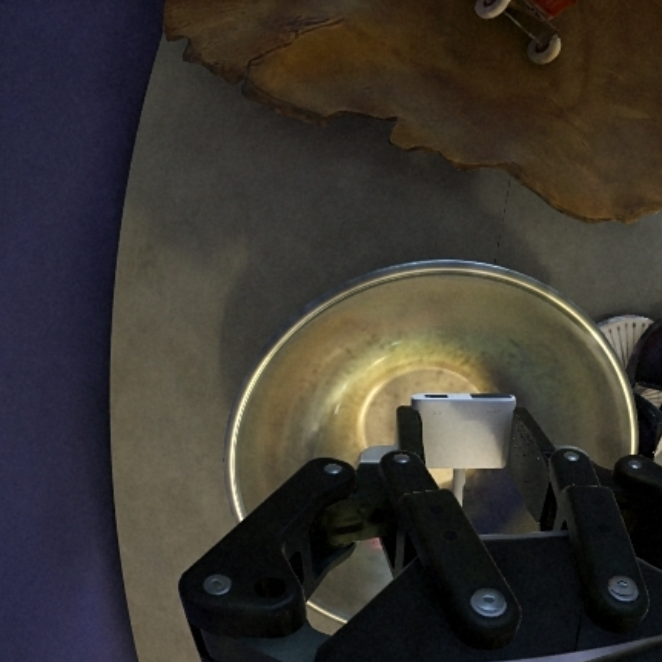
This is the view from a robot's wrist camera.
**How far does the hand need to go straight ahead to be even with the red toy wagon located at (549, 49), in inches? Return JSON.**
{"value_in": 3.4}

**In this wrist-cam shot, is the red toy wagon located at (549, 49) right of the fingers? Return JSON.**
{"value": true}

